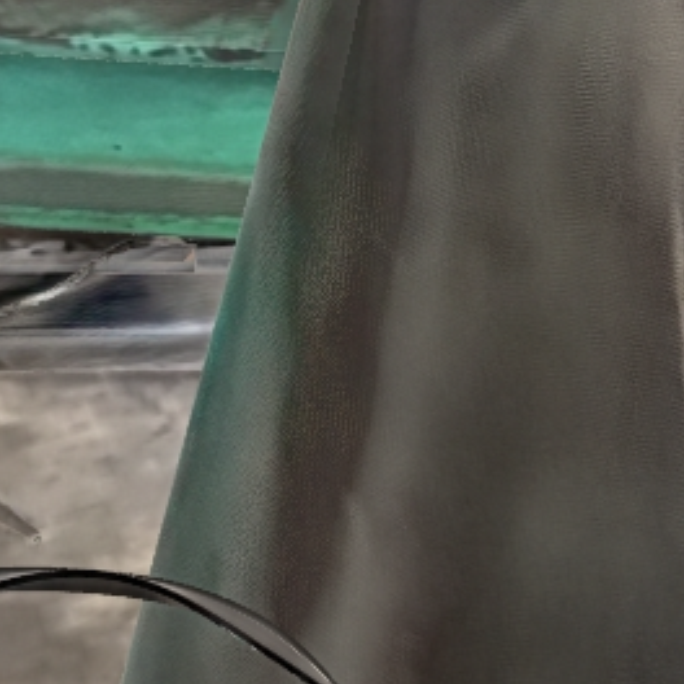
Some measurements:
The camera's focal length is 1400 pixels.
does point (646, 522) sit further than 16 centimetres away from the lens
Answer yes or no.
Yes

Is the distance from the camera to point (270, 340) smaller than the distance from the camera to point (283, 594)? Answer yes or no.
No

From the camera, how far is point (602, 475)? A rough figure will do. Tell me briefly.
Depth: 23 centimetres.

Would you say point (332, 462) sits under 57 centimetres away from the camera? Answer yes or no.
Yes

Which is farther away in this picture, point (400, 459) or point (452, 682)? Tell me briefly.
Probably point (400, 459).

What's the as-the-crow-flies distance from point (602, 475) to point (400, 459)? A rough figure will do. Tell me briefly.
Around 3 centimetres, point to point.

If I drew a straight line from point (332, 462) to point (283, 594), how long would it be? A rough figure will do. Tell me briefly.
It comes to 3 centimetres.

